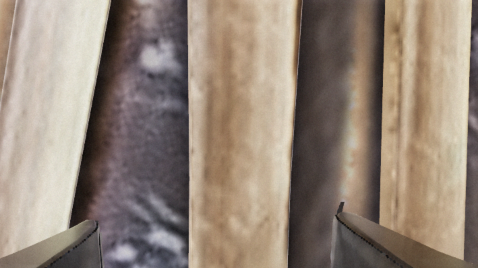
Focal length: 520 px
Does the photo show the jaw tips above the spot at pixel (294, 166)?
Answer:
No.
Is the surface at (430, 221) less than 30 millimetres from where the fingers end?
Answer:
no
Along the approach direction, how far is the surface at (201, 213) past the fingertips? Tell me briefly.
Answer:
Still 22 millimetres.
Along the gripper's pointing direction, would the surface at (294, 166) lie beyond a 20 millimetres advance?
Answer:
yes
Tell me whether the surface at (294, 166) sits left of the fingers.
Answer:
no
